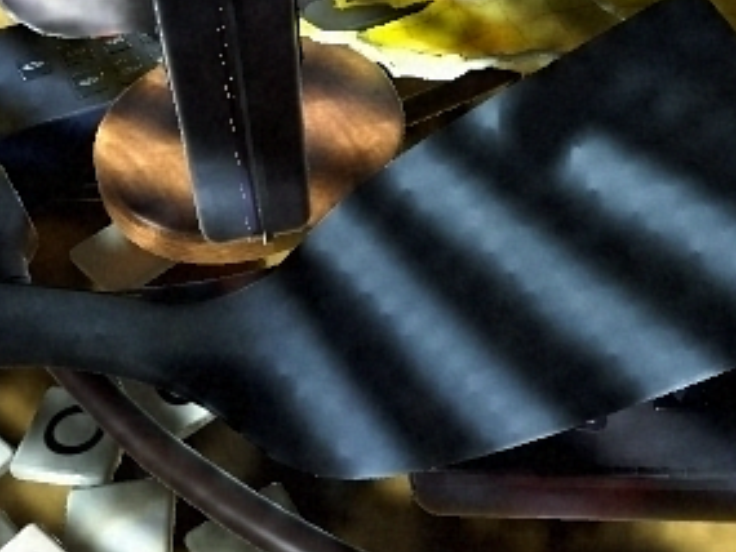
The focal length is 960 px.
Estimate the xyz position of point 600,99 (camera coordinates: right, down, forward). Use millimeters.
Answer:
(47, -35, 187)

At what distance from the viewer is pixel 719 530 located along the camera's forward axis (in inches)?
6.99

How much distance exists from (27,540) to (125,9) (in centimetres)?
12.2

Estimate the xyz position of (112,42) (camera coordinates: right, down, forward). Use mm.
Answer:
(-65, -60, 247)

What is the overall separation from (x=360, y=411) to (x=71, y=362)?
0.171ft

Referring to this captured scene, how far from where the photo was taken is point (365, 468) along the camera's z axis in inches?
6.43

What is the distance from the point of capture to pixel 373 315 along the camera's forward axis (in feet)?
0.602

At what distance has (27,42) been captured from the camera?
24.9 cm

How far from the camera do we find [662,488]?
0.525 ft

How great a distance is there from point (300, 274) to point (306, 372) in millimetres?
27

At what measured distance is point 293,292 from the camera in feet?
0.661

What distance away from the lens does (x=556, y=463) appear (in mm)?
160

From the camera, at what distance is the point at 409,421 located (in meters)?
0.163
